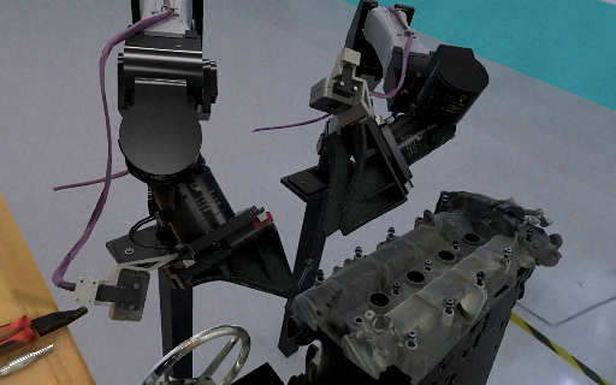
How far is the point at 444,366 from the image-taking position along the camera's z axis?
594 millimetres

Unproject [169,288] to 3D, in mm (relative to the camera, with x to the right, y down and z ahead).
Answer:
(-283, 195, 888)

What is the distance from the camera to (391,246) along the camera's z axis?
68.3 cm

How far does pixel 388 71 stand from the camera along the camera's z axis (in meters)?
0.582

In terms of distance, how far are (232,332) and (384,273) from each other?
0.758ft

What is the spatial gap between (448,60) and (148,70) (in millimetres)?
302

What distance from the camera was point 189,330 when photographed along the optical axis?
3.316 ft

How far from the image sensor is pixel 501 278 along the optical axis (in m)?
0.654

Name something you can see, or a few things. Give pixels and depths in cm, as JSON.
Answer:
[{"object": "chrome handwheel", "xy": [237, 331], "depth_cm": 61.4}, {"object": "silver extension bar", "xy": [16, 363], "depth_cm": 59.4}]

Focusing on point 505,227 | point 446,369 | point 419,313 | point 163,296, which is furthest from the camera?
point 163,296

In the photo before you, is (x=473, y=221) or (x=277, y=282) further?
(x=473, y=221)

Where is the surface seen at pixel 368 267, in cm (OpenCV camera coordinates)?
(8.8, 10.9, 63.2)

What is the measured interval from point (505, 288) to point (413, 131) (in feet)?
1.073

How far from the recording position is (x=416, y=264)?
68.1cm

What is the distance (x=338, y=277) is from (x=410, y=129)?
0.765 feet

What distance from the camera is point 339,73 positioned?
0.475 metres

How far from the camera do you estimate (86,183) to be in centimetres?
72.5

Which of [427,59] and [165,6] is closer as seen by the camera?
[165,6]
